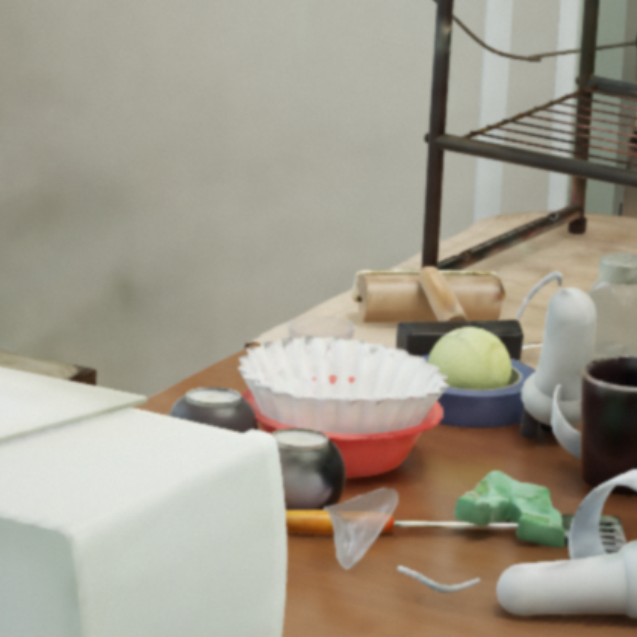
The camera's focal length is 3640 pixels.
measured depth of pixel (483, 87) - 446 centimetres.
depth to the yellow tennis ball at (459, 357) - 281 centimetres.
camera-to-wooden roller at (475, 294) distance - 305 centimetres.
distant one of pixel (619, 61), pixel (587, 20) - Pixel (619, 61).
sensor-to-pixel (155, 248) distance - 468 centimetres.
